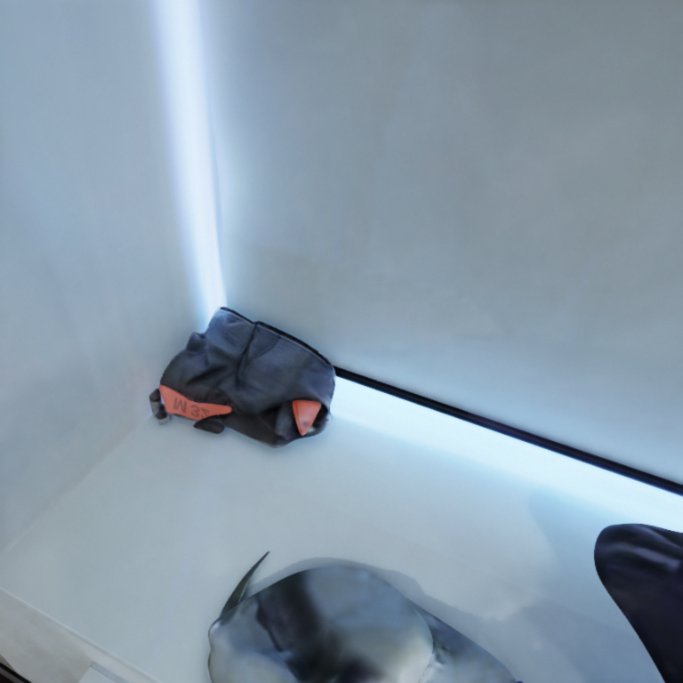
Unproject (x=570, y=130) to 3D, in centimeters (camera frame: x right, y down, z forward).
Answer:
(21.5, -19.8, 43.4)

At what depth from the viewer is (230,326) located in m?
0.699

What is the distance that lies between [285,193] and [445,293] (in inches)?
9.59

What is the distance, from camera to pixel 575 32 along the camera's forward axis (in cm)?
39.2

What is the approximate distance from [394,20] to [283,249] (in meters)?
0.306

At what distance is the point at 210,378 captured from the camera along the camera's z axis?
2.202 feet

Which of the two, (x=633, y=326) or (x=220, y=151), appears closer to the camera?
(x=633, y=326)

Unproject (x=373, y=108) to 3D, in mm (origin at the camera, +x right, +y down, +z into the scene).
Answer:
(34, -249, 492)

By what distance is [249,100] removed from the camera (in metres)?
0.543

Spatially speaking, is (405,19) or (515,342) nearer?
(405,19)

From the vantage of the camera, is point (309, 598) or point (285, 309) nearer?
point (309, 598)

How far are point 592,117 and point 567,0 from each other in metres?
0.097

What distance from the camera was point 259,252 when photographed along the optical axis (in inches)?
26.37

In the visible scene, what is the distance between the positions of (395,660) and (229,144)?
58.7cm

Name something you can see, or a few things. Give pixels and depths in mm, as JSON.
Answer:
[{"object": "dark grey crumpled fabric", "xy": [278, 409], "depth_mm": 665}]

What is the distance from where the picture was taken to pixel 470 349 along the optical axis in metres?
0.611

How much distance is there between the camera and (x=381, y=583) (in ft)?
1.591

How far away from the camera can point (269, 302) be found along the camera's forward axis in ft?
2.334
